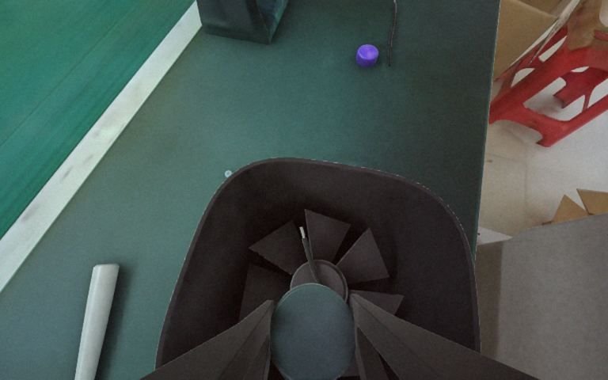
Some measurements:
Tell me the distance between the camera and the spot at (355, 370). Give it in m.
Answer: 0.135 m
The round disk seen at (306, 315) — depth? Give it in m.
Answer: 0.098 m
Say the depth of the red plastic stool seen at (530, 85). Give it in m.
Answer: 0.938 m
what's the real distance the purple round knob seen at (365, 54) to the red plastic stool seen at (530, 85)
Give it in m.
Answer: 1.130 m
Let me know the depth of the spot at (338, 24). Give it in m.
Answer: 0.319 m
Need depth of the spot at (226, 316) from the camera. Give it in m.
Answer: 0.162 m
